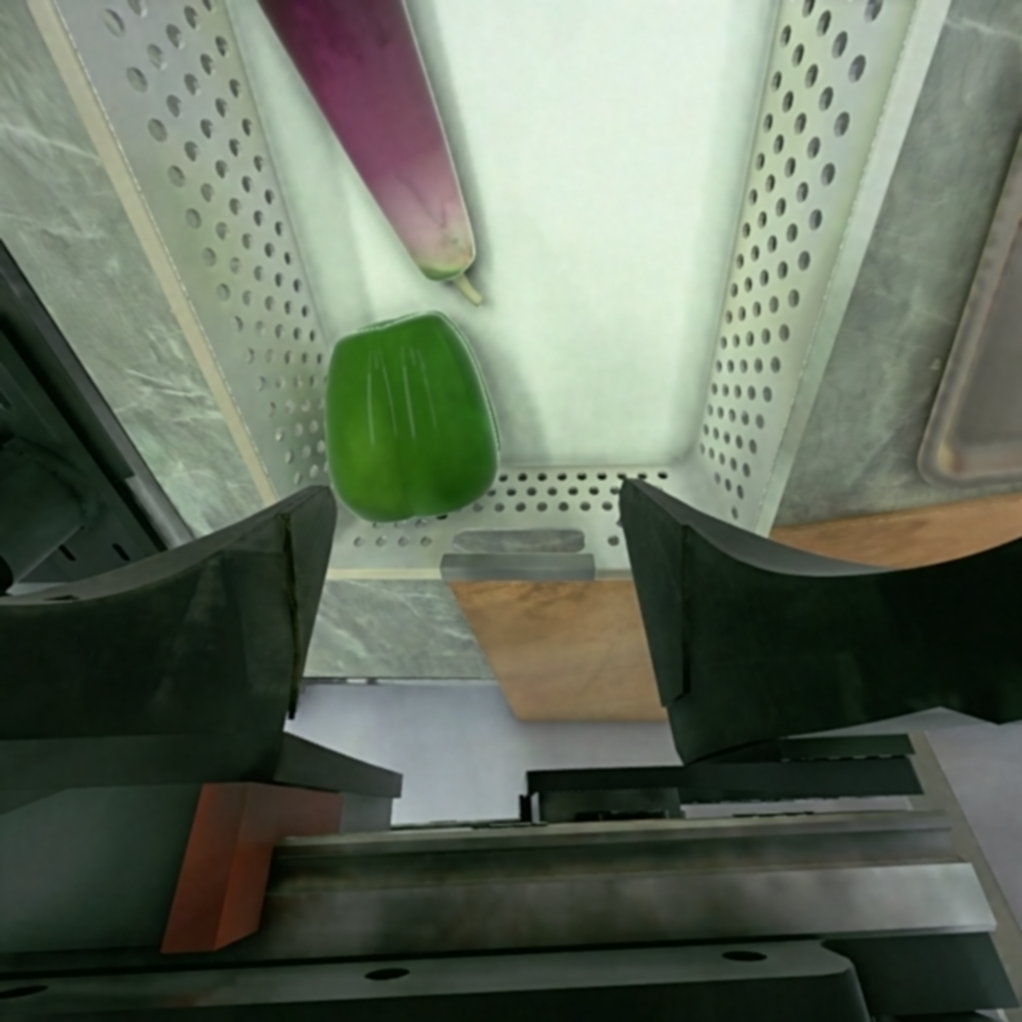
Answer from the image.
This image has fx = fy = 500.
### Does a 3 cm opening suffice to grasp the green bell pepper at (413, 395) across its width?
Nope

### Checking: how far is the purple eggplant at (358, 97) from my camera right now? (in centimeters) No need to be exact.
16 cm

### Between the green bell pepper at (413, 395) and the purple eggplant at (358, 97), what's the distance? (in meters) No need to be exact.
0.10 m

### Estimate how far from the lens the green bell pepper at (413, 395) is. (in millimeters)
195 mm

